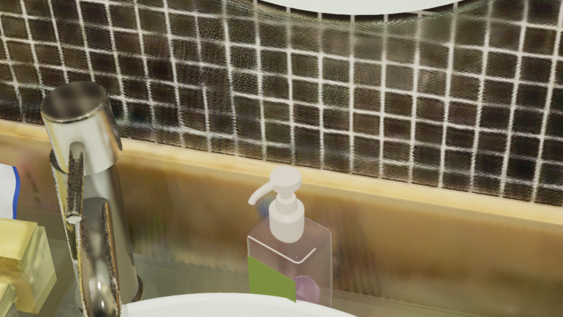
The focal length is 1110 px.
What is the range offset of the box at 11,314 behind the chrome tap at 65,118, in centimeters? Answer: about 11.7 cm
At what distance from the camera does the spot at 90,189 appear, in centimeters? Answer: about 77.1 cm
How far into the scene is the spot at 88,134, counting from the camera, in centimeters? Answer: about 73.3 cm
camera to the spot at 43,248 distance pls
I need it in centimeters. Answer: about 85.1 cm
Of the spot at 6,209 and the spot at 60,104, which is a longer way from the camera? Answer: the spot at 6,209
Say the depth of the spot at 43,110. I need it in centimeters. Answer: about 73.5 cm
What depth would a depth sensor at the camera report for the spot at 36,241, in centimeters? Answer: about 82.4 cm
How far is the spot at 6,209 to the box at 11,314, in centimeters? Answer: about 8.3 cm
